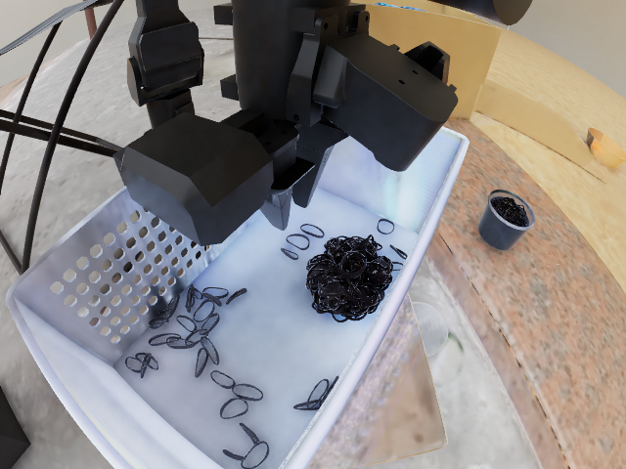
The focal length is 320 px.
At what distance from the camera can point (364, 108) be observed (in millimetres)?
118

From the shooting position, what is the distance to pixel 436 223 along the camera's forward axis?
6.07 inches

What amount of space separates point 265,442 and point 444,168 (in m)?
0.24

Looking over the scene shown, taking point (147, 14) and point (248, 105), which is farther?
point (147, 14)

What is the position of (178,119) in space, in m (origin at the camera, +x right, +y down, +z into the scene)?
(-0.060, -0.051, 0.127)

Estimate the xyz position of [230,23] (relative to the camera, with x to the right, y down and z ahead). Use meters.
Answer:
(-0.038, -0.098, 0.122)

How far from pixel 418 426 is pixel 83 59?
1.956 feet

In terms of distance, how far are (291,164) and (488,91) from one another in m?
1.11

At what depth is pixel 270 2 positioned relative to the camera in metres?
0.10

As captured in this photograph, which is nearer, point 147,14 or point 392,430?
point 392,430

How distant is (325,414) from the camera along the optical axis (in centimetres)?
9.3

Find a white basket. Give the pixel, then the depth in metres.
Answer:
(180, 431), 0.169 metres

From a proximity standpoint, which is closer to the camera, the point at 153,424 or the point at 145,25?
the point at 153,424

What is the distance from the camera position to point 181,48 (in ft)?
0.89

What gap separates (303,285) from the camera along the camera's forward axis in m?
0.25

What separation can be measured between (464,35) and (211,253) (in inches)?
23.73

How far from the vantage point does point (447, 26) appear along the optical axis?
1.530 feet

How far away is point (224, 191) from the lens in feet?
0.35
